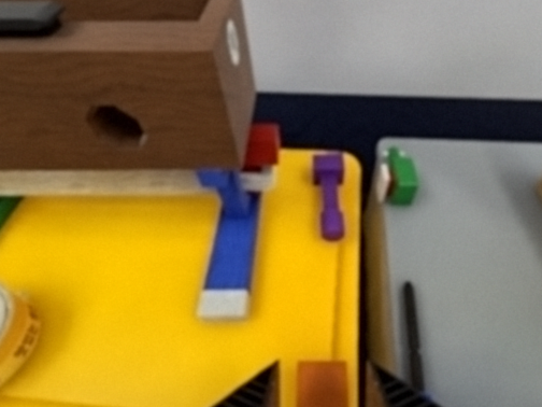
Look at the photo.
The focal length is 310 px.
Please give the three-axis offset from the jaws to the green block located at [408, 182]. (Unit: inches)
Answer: 2.9 right, then 4.3 up, then 4.7 forward
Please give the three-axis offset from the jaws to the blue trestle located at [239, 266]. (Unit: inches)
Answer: 2.4 left, then 1.7 up, then 3.3 forward
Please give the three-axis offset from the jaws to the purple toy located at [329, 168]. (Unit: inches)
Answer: 0.4 right, then 4.9 up, then 5.5 forward
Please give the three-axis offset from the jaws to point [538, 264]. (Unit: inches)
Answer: 6.9 right, then 1.7 up, then 4.0 forward
